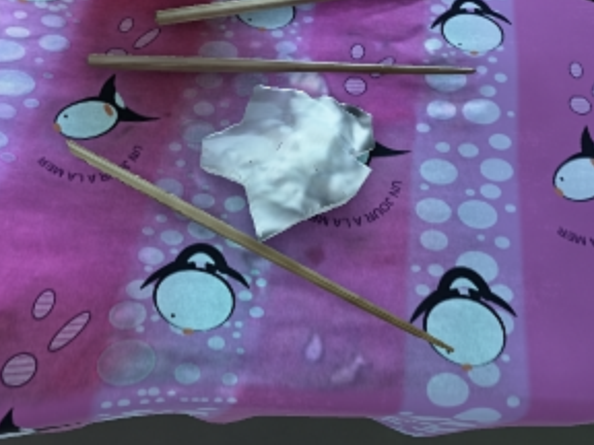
### How far does the camera sit from the wooden chopstick near (221, 229)? Roughly is fine. Write numbers in words.
Thirty-one centimetres

### how far away is the crumpled white tissue near (318, 165) from the camera in this shot
Roughly is fine. Write numbers in words.
Thirty-two centimetres

### depth of the spot at pixel (421, 66)
Roughly is fine. Write numbers in words.
Thirty-seven centimetres

### camera to the spot at pixel (289, 186) distance pls
Roughly is fine. Write numbers in words.
Thirty-one centimetres

### distance camera the spot at pixel (316, 62)
Roughly is fine. Write numbers in words.
Thirty-six centimetres

### the camera and the spot at pixel (161, 190) more than 80 centimetres apart? Write 1 for yes and 0 for no.
0

### Are the camera and the spot at pixel (217, 145) separated by more than 20 centimetres? Write 1 for yes and 0 for no.
1

